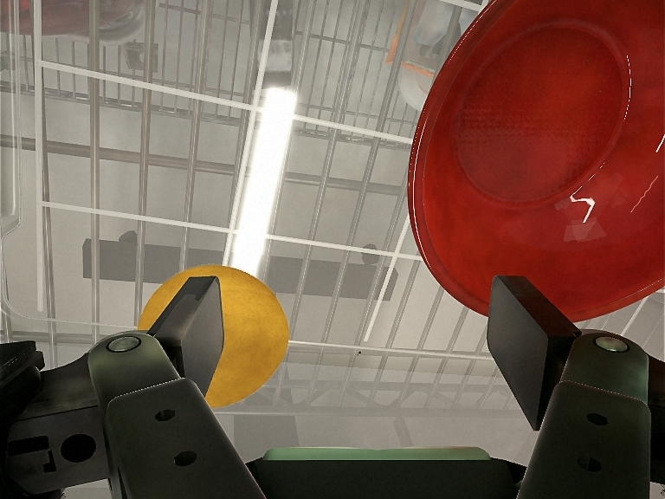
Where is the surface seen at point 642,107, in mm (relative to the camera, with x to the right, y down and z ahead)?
(144, -66, 241)

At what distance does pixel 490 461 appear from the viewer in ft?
0.218

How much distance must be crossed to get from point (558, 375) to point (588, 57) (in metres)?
0.185

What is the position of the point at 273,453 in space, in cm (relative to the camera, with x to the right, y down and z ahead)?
(-0.8, 2.7, 6.9)

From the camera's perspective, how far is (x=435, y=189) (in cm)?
22.8

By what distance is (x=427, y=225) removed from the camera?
199 mm

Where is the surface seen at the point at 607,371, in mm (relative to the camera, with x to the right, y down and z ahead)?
(43, 19, 82)

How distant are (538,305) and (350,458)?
0.208 feet

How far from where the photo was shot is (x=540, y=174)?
0.255 meters

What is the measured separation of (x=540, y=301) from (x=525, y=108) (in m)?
0.148

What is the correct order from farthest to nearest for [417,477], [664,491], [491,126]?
[491,126] → [664,491] → [417,477]

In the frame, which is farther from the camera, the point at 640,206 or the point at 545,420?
the point at 640,206

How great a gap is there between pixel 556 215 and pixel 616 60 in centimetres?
7.5

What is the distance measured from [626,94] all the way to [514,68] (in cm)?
6.0

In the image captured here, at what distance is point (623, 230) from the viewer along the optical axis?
0.251m

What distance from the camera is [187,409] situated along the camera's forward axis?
6.5 centimetres

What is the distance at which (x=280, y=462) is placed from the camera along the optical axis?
0.218ft

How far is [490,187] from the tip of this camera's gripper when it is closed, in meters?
0.138

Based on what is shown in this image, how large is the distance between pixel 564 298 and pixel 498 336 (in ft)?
0.430

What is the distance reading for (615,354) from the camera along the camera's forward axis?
0.284 ft

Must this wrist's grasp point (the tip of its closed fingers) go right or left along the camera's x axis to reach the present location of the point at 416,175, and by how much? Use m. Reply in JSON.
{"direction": "right", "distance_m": 0.024}

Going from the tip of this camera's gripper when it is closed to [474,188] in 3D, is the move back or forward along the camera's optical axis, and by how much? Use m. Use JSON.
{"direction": "forward", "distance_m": 0.108}

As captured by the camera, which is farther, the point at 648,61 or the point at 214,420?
the point at 648,61

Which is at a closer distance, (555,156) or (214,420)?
(214,420)

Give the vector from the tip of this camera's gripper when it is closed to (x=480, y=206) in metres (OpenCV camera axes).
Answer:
(0.066, -0.035, 0.109)

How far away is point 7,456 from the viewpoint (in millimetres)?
82

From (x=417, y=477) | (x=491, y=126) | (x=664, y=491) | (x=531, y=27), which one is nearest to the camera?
(x=417, y=477)
